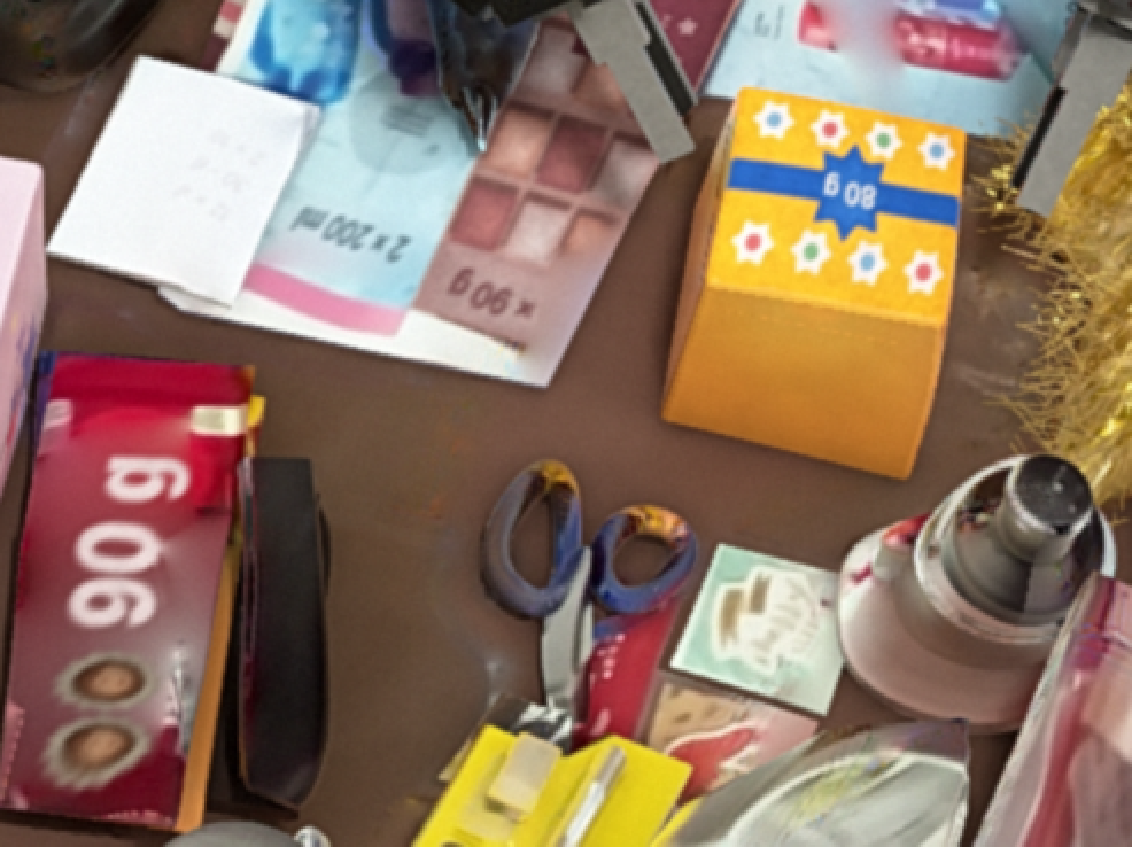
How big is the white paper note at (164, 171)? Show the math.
Physical size: about 7.3 cm
Opposite edges: (97, 142), (268, 218)
Size in the image = sqrt((268 - 97)^2 + (218 - 142)^2) = 187 px
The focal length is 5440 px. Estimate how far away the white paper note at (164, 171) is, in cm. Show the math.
Distance = focal length * physical size / size in the image = 5440 * 7.3 / 187 = 212.4 cm
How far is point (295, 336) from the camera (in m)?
2.047
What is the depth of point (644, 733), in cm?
198.4
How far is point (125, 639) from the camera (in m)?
1.945
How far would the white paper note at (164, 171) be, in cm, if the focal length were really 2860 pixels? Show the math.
Distance = focal length * physical size / size in the image = 2860 * 7.3 / 187 = 111.6 cm
